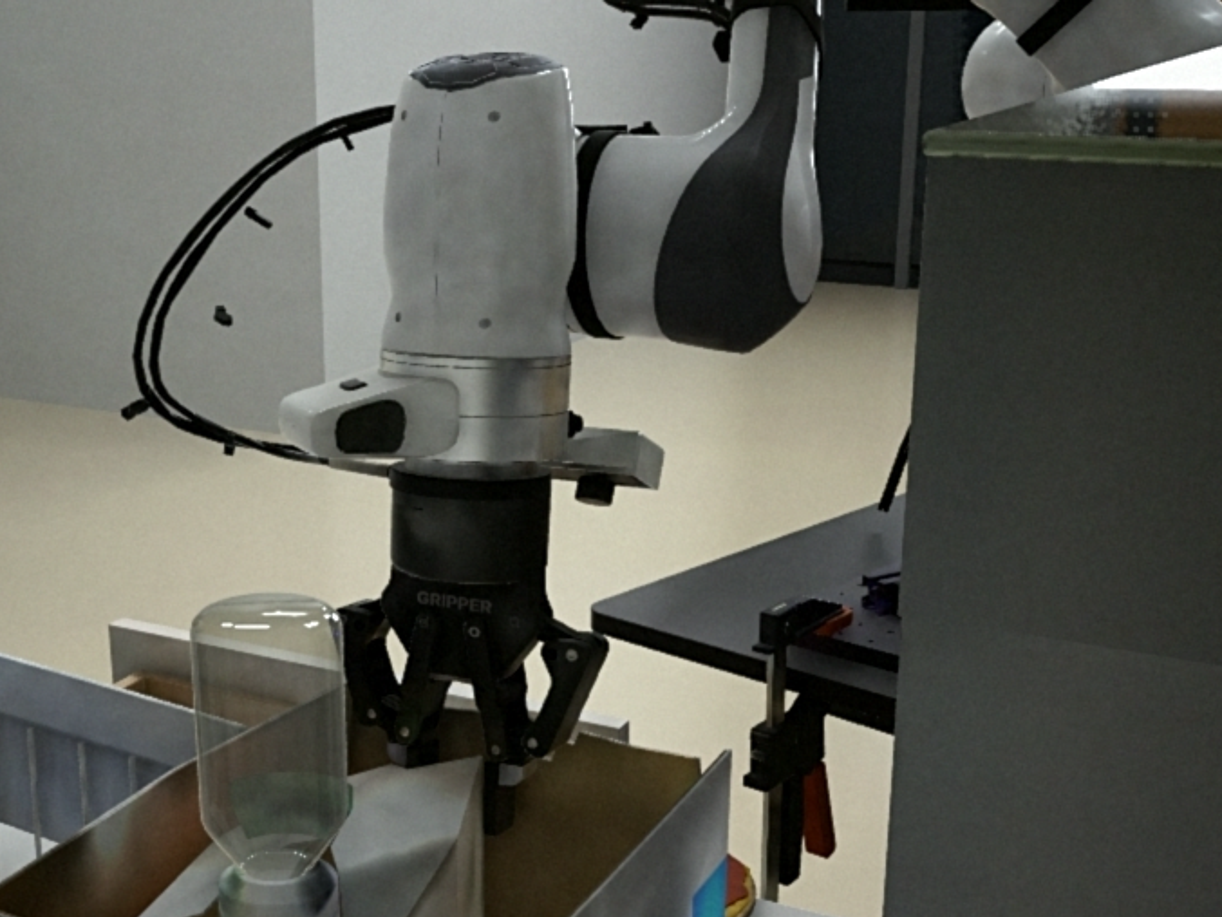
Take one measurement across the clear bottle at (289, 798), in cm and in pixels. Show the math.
Physical size ≈ 6.0 cm
Edges: (200, 804), (352, 795)
Apparent size = √((352 - 200)² + (804 - 795)²) = 152 px
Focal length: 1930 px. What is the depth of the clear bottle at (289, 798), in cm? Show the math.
Depth = focal length · physical size / apparent size = 1930 · 6.0 / 152 = 76.2 cm
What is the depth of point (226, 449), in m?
1.02
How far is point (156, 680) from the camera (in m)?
1.53
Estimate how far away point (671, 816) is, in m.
0.82
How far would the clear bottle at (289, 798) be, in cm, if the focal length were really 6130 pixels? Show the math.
Depth = focal length · physical size / apparent size = 6130 · 6.0 / 152 = 242.0 cm
